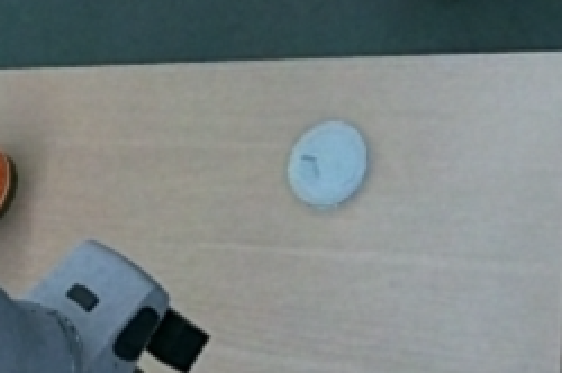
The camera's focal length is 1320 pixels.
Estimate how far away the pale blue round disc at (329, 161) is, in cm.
108.3
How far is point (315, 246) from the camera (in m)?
1.053
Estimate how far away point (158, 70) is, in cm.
122.8
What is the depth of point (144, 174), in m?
1.192
